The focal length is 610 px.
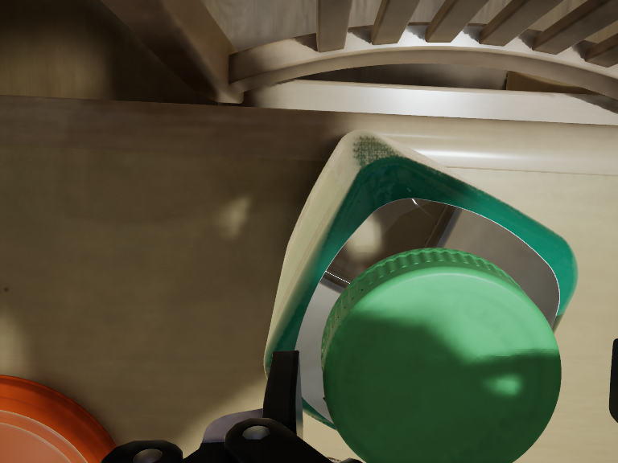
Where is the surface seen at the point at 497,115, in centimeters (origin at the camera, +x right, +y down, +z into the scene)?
(19.6, -12.1, 63.3)

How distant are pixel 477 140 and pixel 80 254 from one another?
230 mm

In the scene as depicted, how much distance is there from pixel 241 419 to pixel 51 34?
1110 millimetres

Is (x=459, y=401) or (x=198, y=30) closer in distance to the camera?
(x=459, y=401)

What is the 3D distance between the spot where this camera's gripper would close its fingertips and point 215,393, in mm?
225

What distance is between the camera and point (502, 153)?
0.328 m

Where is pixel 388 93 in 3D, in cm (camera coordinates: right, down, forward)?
(8.2, -14.3, 63.1)

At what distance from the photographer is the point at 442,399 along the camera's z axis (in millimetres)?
148

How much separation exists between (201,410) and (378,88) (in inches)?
15.48

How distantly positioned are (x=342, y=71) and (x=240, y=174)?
787 mm

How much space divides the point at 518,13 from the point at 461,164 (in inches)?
6.37

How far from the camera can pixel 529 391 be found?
147 mm

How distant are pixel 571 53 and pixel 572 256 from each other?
39.9cm

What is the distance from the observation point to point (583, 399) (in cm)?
35.7

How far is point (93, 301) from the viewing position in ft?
1.151

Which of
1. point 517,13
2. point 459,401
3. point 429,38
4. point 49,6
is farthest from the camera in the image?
point 49,6

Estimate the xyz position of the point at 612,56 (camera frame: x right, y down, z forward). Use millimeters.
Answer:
(243, -140, 487)

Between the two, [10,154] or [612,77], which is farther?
[612,77]

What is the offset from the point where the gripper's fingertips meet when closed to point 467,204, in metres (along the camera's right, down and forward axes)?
(0.007, -0.043, 0.004)

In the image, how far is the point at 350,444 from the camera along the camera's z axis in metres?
0.151

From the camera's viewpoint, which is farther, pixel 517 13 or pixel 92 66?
pixel 92 66

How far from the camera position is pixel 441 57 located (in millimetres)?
548

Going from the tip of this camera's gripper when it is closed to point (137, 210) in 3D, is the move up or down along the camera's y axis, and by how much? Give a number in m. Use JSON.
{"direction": "up", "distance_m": 0.047}

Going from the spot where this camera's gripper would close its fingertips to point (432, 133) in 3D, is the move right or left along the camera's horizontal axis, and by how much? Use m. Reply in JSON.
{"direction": "right", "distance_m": 0.029}

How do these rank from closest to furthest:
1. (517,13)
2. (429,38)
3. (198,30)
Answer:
1. (198,30)
2. (517,13)
3. (429,38)

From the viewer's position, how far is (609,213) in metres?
0.333

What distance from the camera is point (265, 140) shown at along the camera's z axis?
12.96 inches
